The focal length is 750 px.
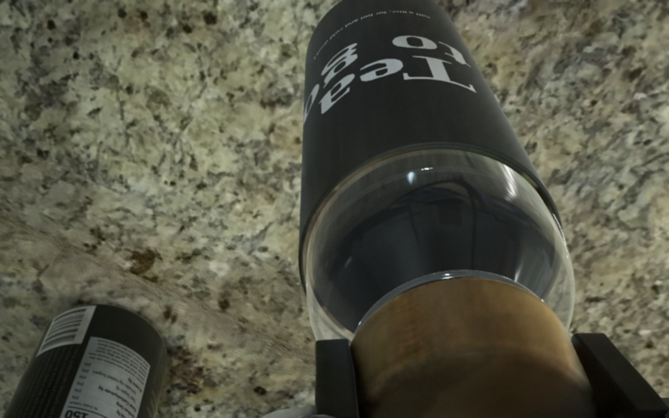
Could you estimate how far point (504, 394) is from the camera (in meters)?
0.138

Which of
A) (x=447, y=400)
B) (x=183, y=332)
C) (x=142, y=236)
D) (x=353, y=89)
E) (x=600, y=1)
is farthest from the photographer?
(x=142, y=236)

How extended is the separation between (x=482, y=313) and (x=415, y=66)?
0.111 metres

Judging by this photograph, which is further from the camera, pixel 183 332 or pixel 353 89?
pixel 183 332

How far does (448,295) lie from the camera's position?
5.83 inches

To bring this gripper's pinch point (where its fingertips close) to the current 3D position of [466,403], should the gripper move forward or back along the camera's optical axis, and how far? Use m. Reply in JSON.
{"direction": "back", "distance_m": 0.029}

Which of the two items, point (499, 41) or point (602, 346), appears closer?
point (602, 346)

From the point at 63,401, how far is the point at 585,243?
35.7cm

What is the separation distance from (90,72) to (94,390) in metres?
0.203

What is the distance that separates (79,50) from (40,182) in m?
0.083

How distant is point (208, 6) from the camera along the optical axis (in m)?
0.427

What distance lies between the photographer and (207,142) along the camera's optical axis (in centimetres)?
47.0

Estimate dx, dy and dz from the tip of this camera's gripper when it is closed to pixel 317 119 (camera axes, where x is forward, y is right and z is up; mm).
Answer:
(70, -32, 65)

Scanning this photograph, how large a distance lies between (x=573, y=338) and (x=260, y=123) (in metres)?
0.329

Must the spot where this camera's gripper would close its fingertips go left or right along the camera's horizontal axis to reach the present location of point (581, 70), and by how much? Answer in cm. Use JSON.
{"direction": "right", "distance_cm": 12.3}

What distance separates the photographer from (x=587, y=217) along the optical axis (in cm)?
50.7

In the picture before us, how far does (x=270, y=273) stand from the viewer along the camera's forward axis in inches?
20.05

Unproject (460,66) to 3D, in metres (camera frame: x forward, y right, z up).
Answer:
(0.244, 0.041, 0.046)

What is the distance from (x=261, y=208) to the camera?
495 millimetres

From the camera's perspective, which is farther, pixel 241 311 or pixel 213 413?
pixel 241 311

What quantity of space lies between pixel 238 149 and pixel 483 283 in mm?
339

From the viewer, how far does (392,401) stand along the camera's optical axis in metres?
0.139

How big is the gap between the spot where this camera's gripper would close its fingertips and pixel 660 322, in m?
0.446

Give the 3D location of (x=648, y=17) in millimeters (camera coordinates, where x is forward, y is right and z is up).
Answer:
(439, 184, 112)

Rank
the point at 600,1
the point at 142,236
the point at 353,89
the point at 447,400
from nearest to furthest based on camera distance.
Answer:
1. the point at 447,400
2. the point at 353,89
3. the point at 600,1
4. the point at 142,236

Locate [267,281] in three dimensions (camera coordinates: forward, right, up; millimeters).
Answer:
(500, -45, -49)

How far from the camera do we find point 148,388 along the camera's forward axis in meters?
0.354
